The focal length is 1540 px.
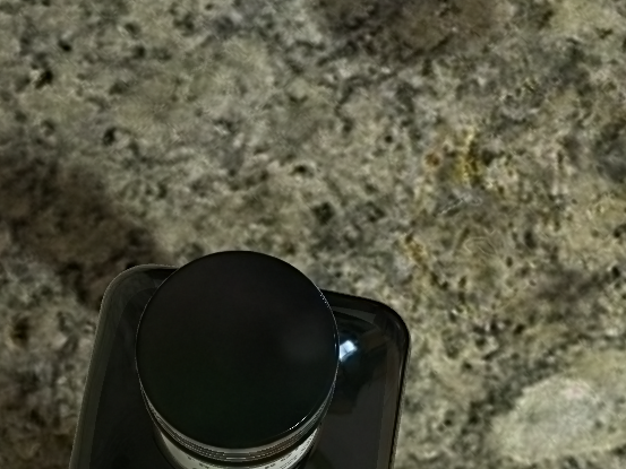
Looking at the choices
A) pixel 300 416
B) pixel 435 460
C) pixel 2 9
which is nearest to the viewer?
pixel 300 416

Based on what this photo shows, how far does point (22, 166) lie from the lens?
0.56m

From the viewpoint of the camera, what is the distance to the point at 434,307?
55.5 cm

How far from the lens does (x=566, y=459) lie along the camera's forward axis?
543mm

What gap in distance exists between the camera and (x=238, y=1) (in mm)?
582

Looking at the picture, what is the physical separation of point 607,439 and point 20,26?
10.29 inches

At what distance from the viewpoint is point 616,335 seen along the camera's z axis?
55.5 centimetres

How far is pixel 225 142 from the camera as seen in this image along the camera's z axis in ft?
1.86

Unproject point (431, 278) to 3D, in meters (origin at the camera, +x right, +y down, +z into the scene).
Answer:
(0.043, 0.016, 0.557)

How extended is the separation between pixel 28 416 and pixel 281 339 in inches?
12.54

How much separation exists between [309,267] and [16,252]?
10.4 centimetres

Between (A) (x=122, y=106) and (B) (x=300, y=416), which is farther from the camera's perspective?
(A) (x=122, y=106)

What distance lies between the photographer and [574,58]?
1.911 feet

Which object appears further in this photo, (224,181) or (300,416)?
(224,181)

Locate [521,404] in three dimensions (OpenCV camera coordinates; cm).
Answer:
(7.5, 6.1, 54.7)

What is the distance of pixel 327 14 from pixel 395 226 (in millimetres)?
86

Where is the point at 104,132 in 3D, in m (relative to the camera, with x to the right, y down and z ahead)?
(-0.075, -0.037, 0.566)

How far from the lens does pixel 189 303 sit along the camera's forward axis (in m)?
0.24

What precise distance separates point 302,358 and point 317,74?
34.9cm

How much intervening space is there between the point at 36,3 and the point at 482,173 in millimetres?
176

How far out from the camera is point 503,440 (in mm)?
543

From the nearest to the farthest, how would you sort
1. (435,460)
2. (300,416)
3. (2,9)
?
1. (300,416)
2. (435,460)
3. (2,9)

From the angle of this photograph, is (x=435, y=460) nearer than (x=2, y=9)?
Yes
